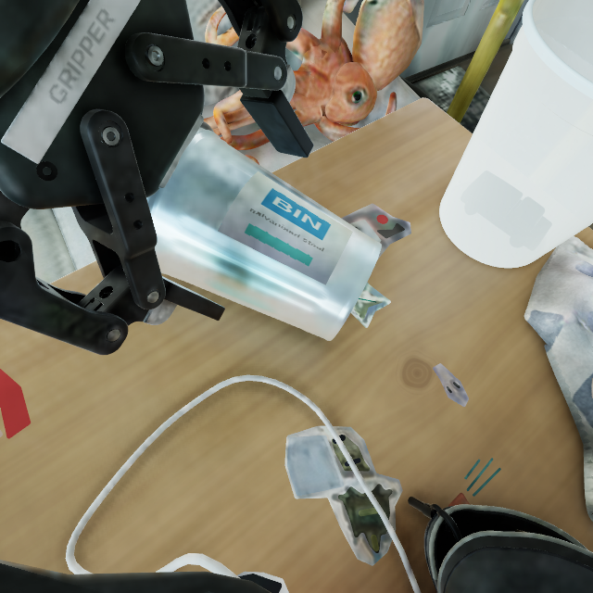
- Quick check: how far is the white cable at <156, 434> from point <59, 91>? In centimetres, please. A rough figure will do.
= 15
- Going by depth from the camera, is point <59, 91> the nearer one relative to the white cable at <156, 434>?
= Yes.
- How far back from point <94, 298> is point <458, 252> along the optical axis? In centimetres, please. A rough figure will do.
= 14
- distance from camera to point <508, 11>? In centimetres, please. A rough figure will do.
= 107
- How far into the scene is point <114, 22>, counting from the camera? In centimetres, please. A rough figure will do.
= 10
